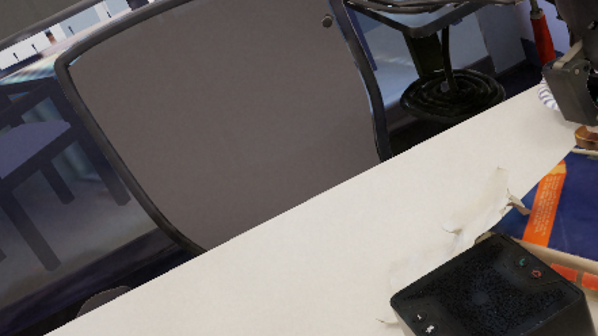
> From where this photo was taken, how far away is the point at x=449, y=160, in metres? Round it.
Around 0.89 m
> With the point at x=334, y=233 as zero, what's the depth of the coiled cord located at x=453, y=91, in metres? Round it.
Around 0.38 m
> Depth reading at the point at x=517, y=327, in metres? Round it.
Around 0.53 m
